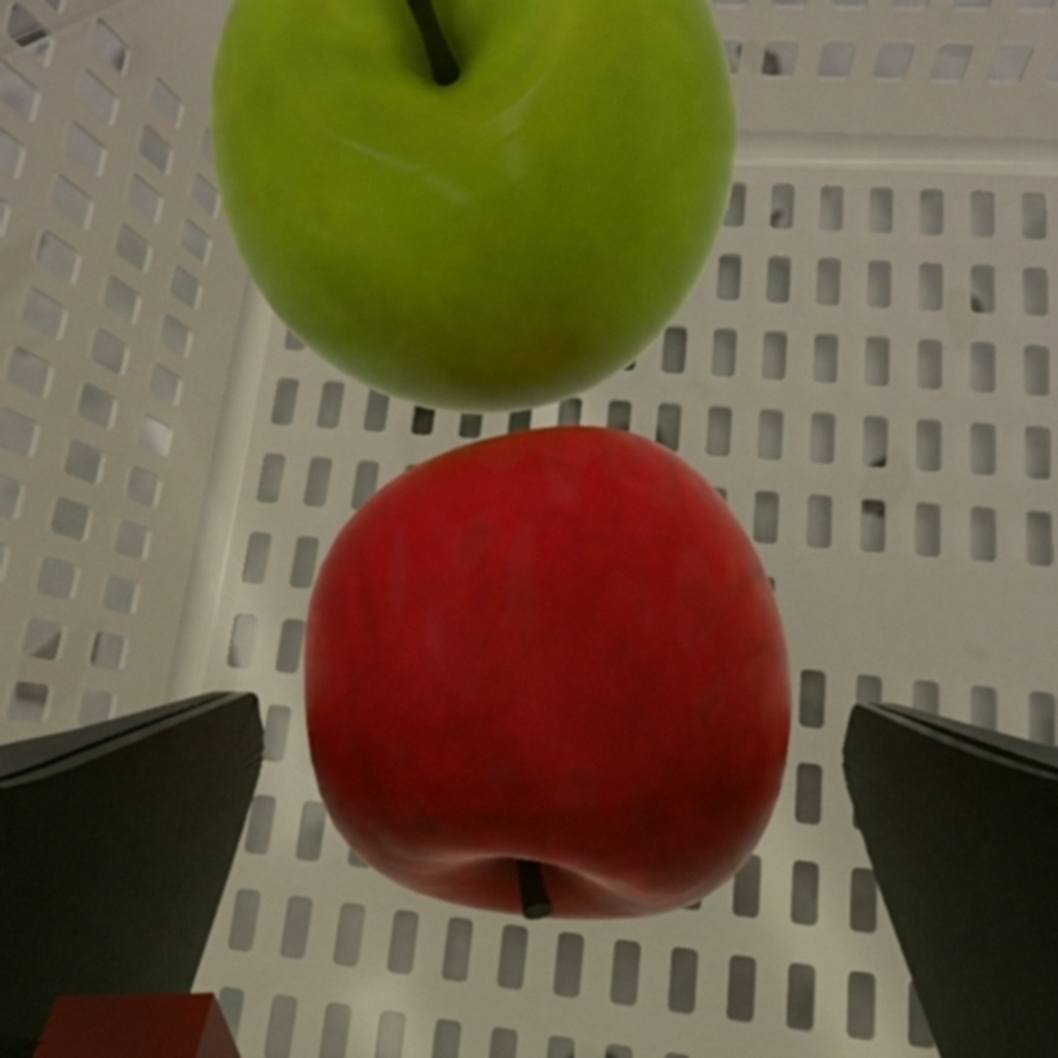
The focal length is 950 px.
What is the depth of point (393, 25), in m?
0.128
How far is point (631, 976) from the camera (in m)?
0.164
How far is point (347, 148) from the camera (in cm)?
11.7
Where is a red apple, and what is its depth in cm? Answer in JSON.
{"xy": [605, 728], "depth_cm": 10.3}
